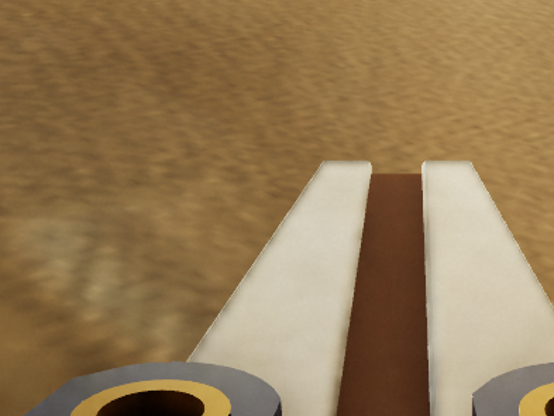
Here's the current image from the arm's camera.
How much farther forward along the tool axis is the surface at x=137, y=336 than the fingertips?
1.9cm.
What's the horizontal offset of the surface at x=137, y=336 from the tool tip in this view?
2.9cm to the left.
